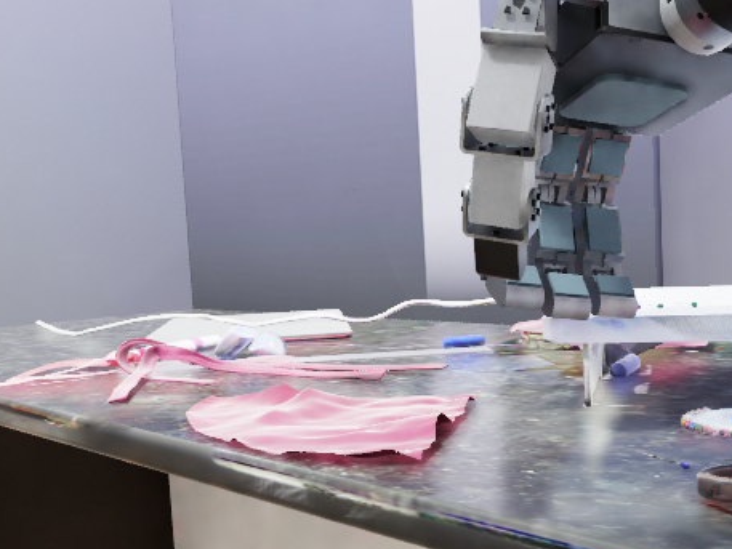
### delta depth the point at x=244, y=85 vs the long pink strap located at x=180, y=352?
78cm

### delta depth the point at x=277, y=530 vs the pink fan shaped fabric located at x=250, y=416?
39cm

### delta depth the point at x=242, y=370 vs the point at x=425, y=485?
46cm

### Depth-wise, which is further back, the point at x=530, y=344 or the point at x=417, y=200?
the point at x=417, y=200

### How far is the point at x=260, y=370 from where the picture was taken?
96cm

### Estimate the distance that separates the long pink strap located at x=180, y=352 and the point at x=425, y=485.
54cm

